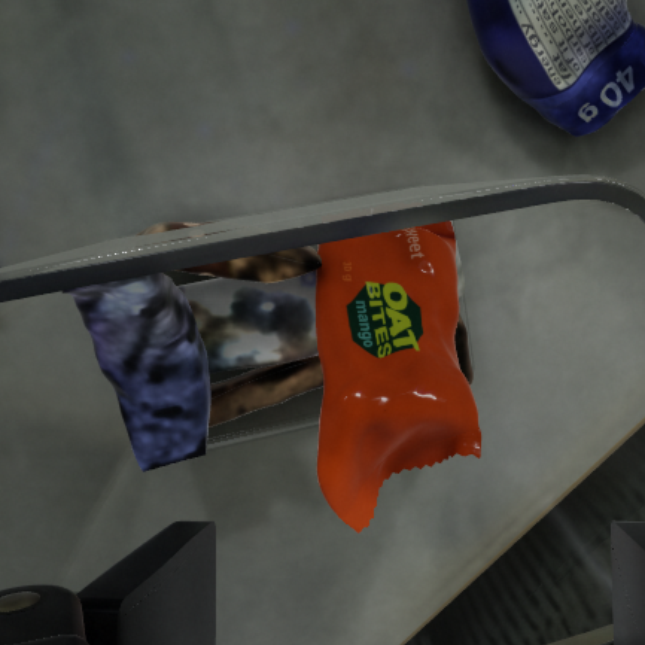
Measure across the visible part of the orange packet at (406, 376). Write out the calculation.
Physical size ≈ 4.2 cm
Edge pixels: (323, 387), (460, 369)
Size in pixels = √((460 - 323)² + (387 - 369)²) = 138 px
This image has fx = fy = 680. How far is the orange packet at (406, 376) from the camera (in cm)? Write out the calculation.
Depth = focal length × physical size / size in pixels = 680 × 4.2 / 138 = 20.7 cm
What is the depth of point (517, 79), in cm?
25.0
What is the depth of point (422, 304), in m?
0.222
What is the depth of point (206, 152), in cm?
25.3
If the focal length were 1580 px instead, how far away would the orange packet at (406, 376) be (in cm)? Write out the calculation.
Depth = focal length × physical size / size in pixels = 1580 × 4.2 / 138 = 48.1 cm
